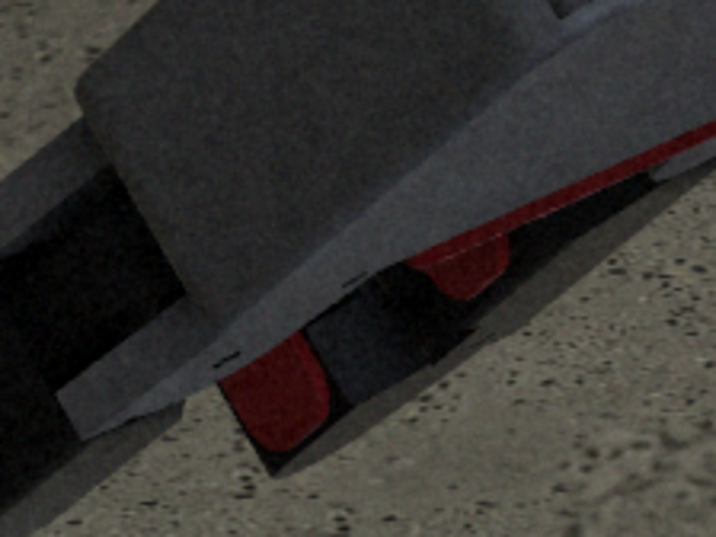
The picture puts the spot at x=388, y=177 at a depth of 87 cm.
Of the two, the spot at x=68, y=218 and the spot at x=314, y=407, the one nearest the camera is the spot at x=68, y=218.
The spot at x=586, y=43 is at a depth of 85 cm.
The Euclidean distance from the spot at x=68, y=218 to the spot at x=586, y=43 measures 14 cm.
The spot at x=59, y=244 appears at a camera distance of 97 cm.
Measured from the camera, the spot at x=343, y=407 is 112 cm away.
